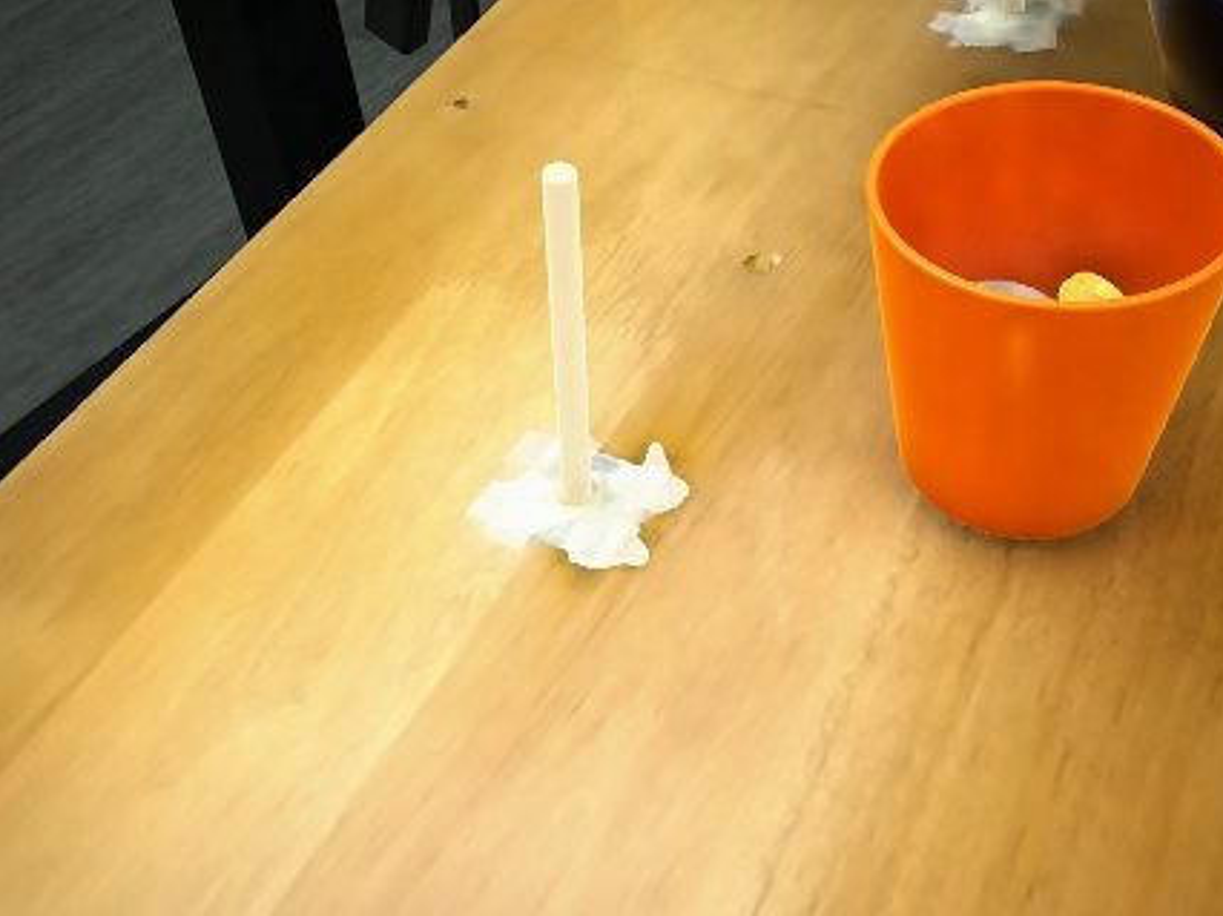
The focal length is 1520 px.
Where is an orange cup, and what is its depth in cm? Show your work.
Location: (1078, 188)
Edge pixels: (925, 499), (1110, 89)
Span in pixels = √((1110 − 925)² + (499 − 89)²) = 450 px
Real span ≈ 10.1 cm
Distance = focal length × real span / span in pixels = 1520 × 10.1 / 450 = 34.1 cm
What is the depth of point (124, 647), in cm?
36.1
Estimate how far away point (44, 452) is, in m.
0.412
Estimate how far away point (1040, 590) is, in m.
0.343
